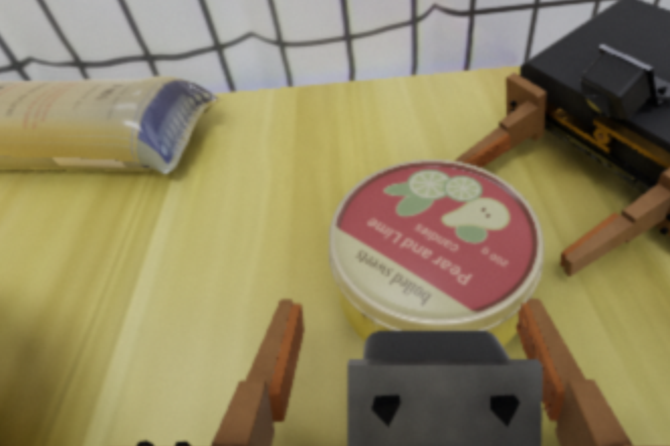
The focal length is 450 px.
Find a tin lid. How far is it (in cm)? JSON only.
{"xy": [467, 245], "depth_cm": 19.8}
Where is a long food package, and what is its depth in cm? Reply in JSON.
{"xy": [138, 130], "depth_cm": 27.6}
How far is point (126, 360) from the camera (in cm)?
20.7
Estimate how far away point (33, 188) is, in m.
0.297
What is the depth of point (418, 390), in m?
0.063
